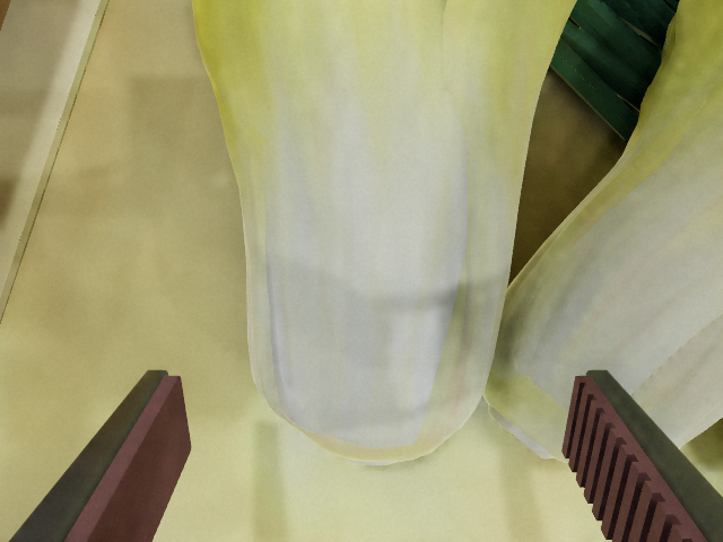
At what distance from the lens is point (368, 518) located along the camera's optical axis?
197 millimetres

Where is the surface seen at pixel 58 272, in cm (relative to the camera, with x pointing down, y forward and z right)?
(0.1, 17.6, -10.1)

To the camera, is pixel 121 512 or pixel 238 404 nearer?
pixel 121 512

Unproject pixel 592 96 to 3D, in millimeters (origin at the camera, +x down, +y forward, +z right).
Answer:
(-68, 206, 90)

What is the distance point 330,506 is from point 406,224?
0.407ft

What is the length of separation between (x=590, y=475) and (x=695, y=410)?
0.208ft

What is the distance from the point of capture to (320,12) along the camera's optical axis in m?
0.110

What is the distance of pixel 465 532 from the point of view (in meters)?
0.205

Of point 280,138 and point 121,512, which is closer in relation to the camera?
point 121,512

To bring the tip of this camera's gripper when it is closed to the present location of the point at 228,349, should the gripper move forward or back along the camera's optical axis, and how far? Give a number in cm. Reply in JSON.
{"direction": "forward", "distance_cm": 6.3}

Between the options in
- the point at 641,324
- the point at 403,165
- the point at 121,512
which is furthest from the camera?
the point at 641,324

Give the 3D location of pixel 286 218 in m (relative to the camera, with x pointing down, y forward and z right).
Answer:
(-0.013, 0.127, -0.018)

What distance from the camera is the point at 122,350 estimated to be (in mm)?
180

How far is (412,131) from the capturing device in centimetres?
11.5

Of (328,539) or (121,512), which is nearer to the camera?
(121,512)

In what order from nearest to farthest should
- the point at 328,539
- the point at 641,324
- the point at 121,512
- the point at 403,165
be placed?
1. the point at 121,512
2. the point at 403,165
3. the point at 641,324
4. the point at 328,539

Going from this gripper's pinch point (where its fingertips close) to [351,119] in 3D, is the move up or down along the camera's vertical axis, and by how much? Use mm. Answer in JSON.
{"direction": "up", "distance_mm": 57}

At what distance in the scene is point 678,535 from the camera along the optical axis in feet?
0.237

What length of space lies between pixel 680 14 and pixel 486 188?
0.110 meters

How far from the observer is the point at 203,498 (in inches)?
7.27

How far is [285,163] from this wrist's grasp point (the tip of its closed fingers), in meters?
0.054

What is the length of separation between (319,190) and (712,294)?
0.104 m

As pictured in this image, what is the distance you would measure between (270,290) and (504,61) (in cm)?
8.0

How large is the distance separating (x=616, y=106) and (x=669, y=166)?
0.233 ft

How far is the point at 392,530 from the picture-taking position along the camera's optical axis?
7.83 inches

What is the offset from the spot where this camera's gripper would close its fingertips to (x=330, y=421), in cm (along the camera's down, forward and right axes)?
(1.3, 0.8, -1.1)

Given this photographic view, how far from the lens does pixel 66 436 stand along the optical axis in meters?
0.176
